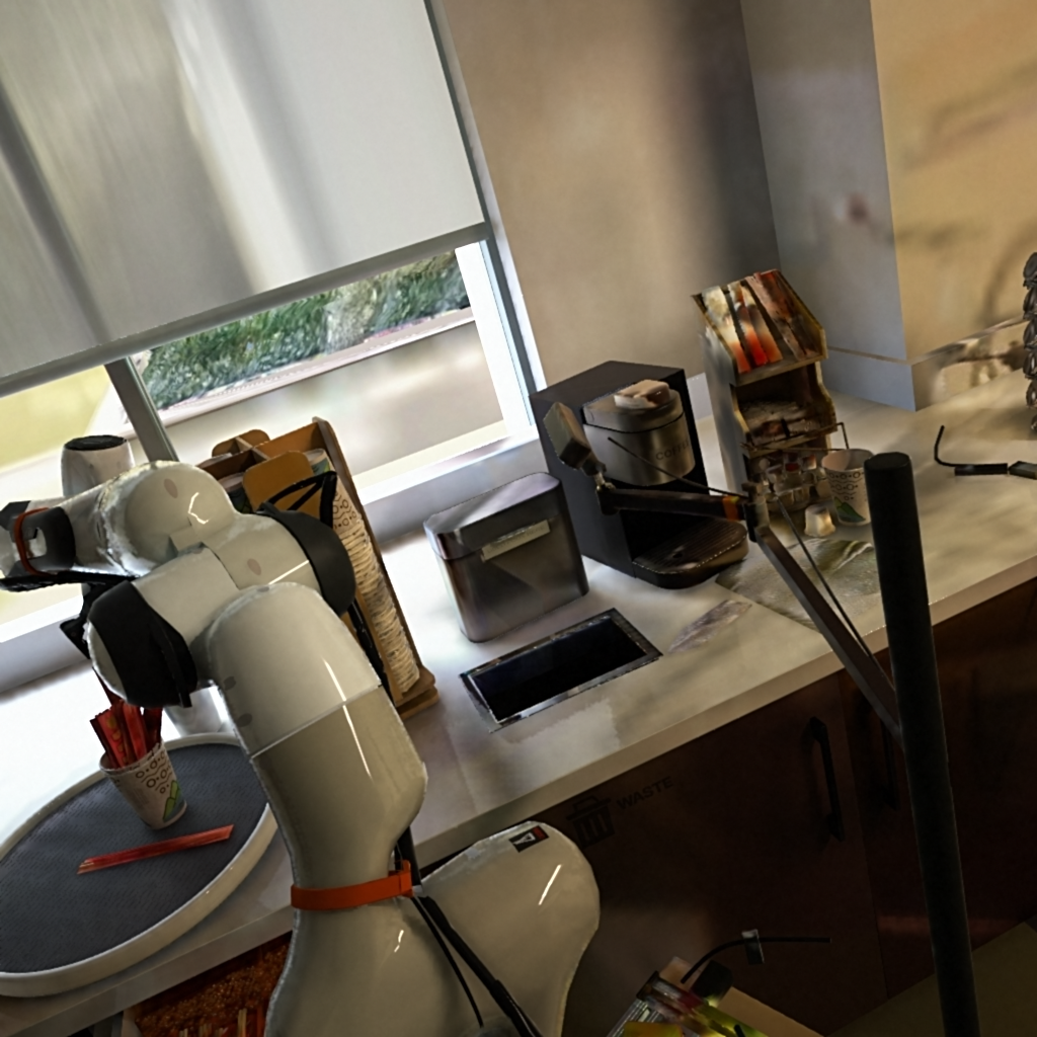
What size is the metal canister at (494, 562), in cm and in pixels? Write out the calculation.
Real size ≈ 24.2 cm
Edge pixels: (443, 580), (575, 534)
Size in pixels = √((575 − 443)² + (580 − 534)²) = 140 px
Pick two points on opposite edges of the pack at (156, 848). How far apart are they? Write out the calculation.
Real size ≈ 22.2 cm
Edge pixels: (79, 867), (230, 831)
Size in pixels = √((230 − 79)² + (867 − 831)²) = 155 px
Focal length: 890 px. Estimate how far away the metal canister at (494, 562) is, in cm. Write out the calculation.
Distance from the camera = focal length × real size / size in pixels = 890 × 24.2 / 140 = 153.8 cm
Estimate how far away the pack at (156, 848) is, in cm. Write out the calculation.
Distance from the camera = focal length × real size / size in pixels = 890 × 22.2 / 155 = 127.5 cm
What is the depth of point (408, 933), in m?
0.597
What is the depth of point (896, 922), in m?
1.493
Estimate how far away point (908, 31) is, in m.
1.696
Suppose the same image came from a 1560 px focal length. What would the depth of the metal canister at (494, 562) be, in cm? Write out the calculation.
Distance from the camera = focal length × real size / size in pixels = 1560 × 24.2 / 140 = 269.7 cm
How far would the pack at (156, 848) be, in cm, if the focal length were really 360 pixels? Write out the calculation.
Distance from the camera = focal length × real size / size in pixels = 360 × 22.2 / 155 = 51.6 cm
